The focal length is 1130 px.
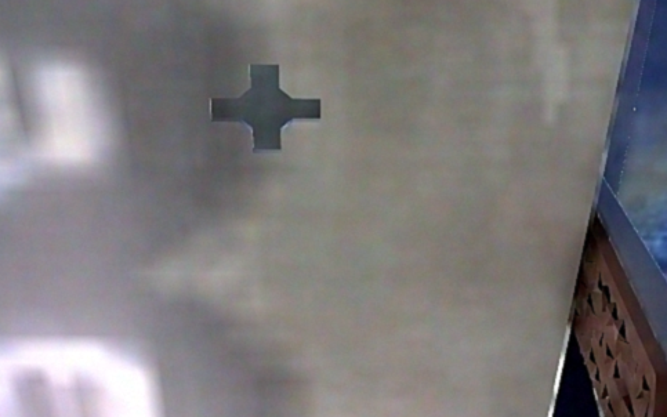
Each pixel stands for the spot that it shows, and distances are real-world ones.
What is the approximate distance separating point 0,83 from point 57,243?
28 mm

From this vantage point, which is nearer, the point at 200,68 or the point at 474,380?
the point at 200,68

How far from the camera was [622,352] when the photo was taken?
0.143 m

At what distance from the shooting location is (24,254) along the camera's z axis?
16.1 cm

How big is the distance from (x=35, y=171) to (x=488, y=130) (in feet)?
0.198

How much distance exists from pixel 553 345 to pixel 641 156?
0.200m

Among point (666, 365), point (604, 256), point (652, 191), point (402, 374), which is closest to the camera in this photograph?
point (666, 365)

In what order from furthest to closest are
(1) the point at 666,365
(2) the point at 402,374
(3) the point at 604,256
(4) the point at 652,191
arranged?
(4) the point at 652,191
(2) the point at 402,374
(3) the point at 604,256
(1) the point at 666,365

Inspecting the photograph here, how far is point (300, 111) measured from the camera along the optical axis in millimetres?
275

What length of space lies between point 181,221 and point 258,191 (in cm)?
1.2

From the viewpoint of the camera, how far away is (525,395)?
18.1 centimetres

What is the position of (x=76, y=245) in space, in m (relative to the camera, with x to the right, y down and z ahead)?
(-0.036, 0.005, 0.159)

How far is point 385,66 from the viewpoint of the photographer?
140mm

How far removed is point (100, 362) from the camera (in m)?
0.176

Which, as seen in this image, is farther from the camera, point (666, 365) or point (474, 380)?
point (474, 380)

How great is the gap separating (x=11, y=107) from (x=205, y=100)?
0.025 m

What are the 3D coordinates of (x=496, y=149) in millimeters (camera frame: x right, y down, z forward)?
(21, -8, 148)

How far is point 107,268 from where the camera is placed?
16.2 cm

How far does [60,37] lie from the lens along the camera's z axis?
0.137 meters

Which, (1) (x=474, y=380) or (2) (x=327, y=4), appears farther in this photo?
(1) (x=474, y=380)

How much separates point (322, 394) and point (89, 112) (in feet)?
0.208

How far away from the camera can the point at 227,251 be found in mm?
160

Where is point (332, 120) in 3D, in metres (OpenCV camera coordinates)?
(0.000, -0.011, 0.145)
